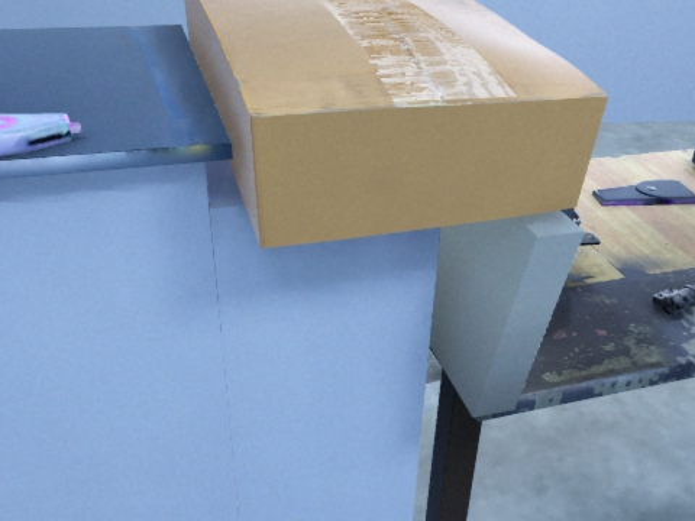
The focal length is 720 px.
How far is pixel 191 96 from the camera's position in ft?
1.794

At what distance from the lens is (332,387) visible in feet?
2.055

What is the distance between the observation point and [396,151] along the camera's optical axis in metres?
0.452

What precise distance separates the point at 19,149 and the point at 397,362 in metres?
0.342

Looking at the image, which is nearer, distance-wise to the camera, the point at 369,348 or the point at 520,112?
the point at 520,112

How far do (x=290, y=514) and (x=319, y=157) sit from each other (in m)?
0.406

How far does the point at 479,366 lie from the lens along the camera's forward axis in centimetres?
59.2

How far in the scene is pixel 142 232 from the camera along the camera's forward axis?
1.662ft

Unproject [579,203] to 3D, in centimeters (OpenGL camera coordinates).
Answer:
(31.7, 7.8, -96.1)

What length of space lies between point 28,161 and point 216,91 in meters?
0.188

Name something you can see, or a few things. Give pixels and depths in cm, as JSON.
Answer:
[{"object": "small metal mechanism", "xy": [676, 298], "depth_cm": 73.2}, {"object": "black snap pouch", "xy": [634, 196], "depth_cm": 96.4}]

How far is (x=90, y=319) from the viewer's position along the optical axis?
0.532 metres

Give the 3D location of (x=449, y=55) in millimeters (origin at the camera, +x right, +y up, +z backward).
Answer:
(71, 143, -497)

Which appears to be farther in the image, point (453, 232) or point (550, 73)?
point (453, 232)

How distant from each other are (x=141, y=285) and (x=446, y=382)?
0.392 m

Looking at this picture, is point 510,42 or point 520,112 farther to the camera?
point 510,42

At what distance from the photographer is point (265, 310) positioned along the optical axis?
1.861 feet

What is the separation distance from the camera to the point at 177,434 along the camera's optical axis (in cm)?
60.9
